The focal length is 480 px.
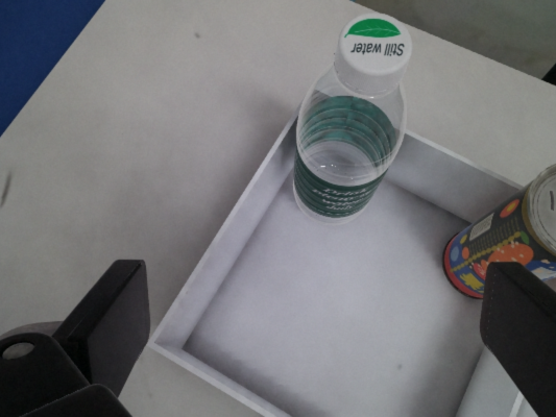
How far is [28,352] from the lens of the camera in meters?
0.076

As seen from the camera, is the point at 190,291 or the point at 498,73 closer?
the point at 190,291

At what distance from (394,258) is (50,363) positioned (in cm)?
31.5

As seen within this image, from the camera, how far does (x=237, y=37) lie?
0.428 metres

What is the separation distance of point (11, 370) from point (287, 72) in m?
0.376

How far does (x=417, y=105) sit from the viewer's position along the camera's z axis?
406mm

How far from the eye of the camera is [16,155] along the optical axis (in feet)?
1.287

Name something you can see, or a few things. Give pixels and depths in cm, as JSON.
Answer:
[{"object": "clear water bottle", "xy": [335, 133], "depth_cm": 23.6}]

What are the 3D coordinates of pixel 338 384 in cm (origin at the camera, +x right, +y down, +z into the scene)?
(4.2, 12.3, 33.5)

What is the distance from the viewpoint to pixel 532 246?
241mm

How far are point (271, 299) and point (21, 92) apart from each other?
0.317 meters

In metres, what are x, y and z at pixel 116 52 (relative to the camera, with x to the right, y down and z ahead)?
(-0.142, -0.137, 0.423)

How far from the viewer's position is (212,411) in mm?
333

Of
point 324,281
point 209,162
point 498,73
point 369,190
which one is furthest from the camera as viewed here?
point 498,73

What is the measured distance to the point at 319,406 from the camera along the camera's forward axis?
0.330m

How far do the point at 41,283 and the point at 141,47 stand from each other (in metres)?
0.216

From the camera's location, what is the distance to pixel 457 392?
33.3cm

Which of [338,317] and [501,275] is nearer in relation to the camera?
[501,275]
